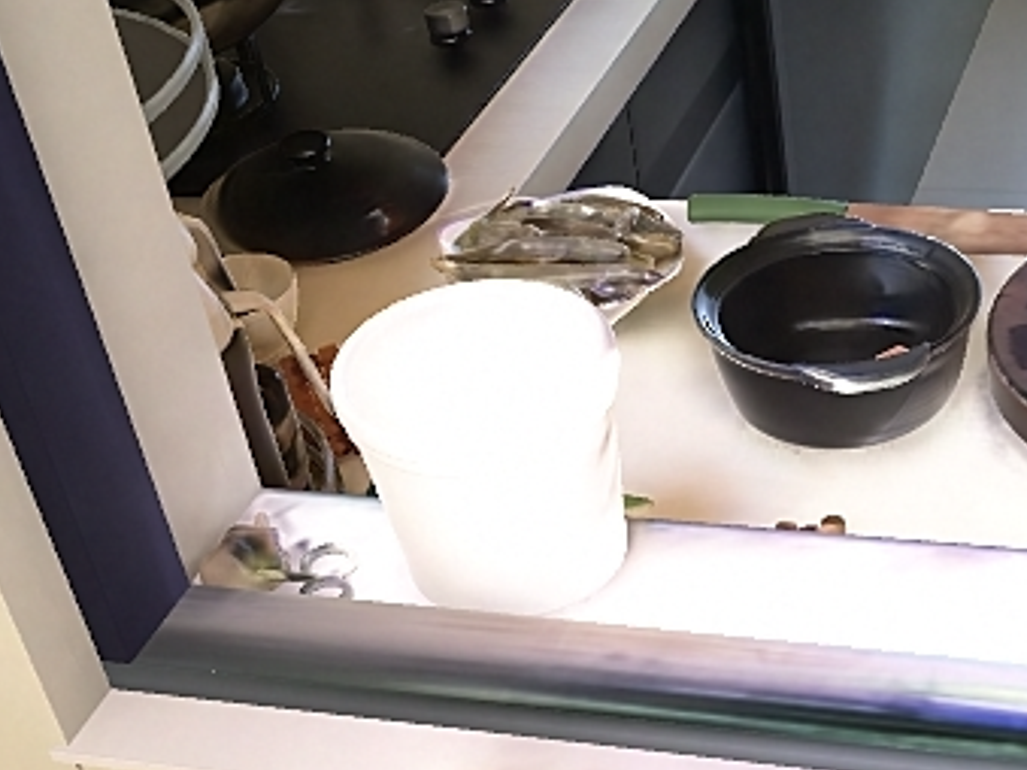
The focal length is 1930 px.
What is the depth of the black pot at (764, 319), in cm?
123.4
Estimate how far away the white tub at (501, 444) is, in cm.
85.2
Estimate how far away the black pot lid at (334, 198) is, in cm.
160.3
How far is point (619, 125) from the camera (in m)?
1.834
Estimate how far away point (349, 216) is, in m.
1.502
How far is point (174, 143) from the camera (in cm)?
96.7
